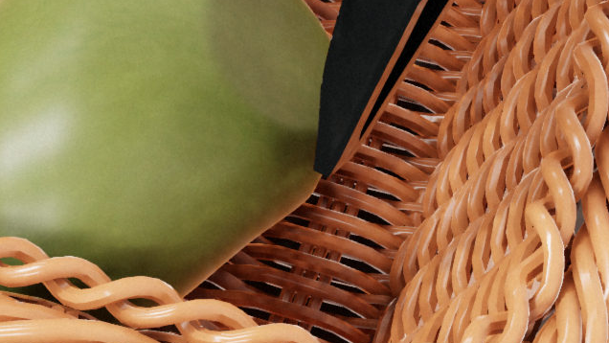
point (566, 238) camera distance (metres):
0.500
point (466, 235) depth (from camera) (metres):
0.537
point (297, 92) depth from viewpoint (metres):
0.538
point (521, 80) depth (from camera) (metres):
0.557
